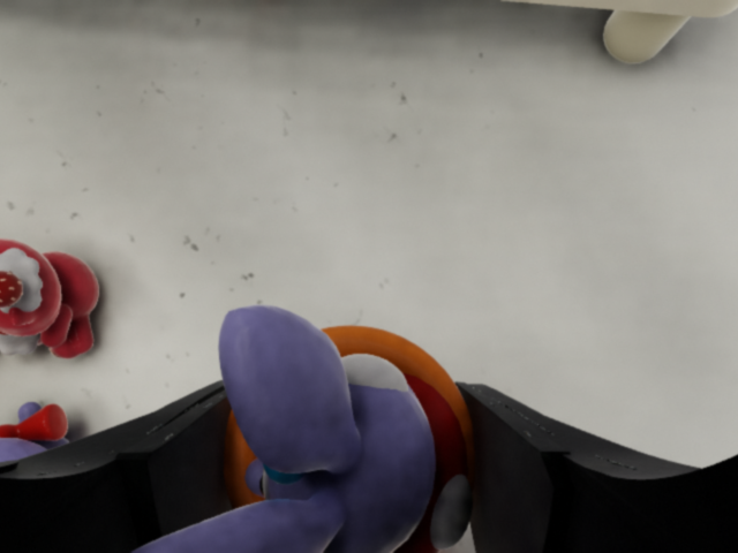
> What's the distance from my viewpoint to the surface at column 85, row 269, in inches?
9.0
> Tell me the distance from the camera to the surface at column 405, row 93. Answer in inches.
9.7
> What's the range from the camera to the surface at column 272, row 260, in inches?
9.4
